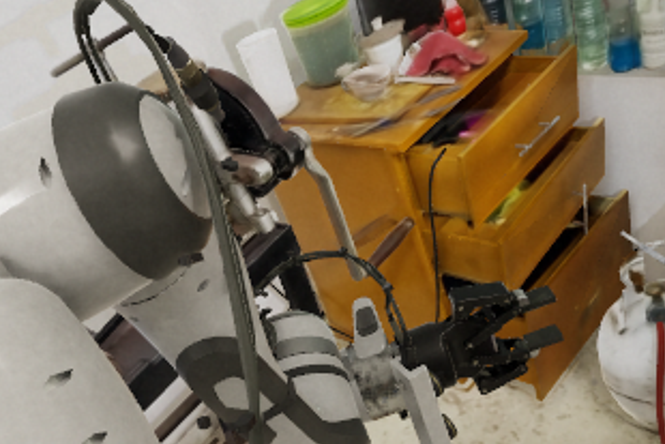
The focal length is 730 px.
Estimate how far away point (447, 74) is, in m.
1.671
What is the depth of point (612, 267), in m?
1.847
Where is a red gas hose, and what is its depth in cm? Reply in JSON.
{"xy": [661, 389], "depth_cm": 140.1}
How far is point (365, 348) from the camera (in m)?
0.781
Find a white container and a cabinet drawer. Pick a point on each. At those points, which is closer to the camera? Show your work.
White container: pixel (252, 52), depth ≈ 174.3 cm
Cabinet drawer: pixel (530, 129), depth ≈ 158.0 cm
Compare the depths: 158.0 < 174.3
Closer to the camera: cabinet drawer
